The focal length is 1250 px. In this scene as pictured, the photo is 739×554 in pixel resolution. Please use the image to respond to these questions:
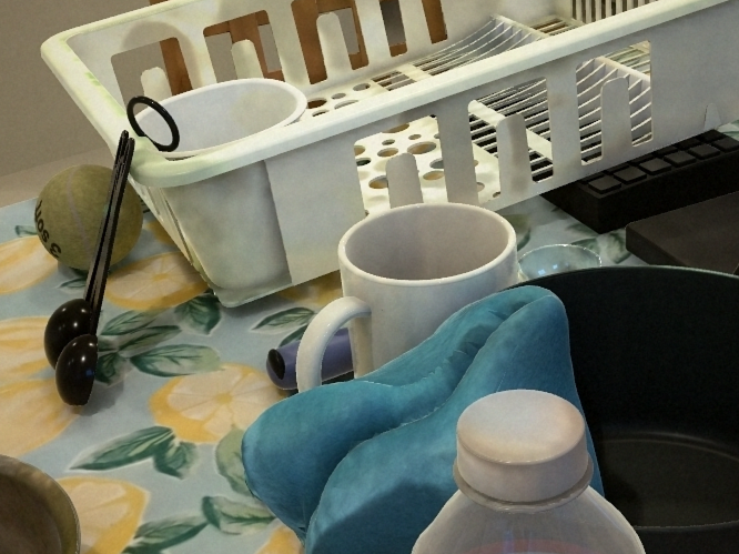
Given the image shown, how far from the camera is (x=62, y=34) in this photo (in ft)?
3.062

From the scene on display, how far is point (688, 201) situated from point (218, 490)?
0.376 meters

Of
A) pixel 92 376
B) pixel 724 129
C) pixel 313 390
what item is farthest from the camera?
pixel 724 129

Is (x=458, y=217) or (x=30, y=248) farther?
(x=30, y=248)

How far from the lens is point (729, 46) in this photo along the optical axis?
31.11 inches

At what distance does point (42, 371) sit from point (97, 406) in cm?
5.7

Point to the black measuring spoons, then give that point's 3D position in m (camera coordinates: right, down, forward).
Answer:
(64, 339), at (-0.164, 0.033, 0.674)

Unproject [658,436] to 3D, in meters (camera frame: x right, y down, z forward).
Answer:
(0.136, 0.075, 0.587)

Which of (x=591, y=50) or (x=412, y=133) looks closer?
(x=591, y=50)

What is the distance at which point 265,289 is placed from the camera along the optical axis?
0.737 m

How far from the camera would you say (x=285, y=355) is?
2.133ft

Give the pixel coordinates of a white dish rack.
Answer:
(254,229)

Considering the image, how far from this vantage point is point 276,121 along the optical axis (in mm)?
759

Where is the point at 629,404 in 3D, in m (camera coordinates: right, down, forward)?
(0.123, 0.060, 0.588)

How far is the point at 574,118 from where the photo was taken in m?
0.765

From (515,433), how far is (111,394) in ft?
1.431

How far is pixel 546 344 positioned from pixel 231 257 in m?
0.315

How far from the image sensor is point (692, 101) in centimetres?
79.9

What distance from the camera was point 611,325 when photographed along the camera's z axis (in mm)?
570
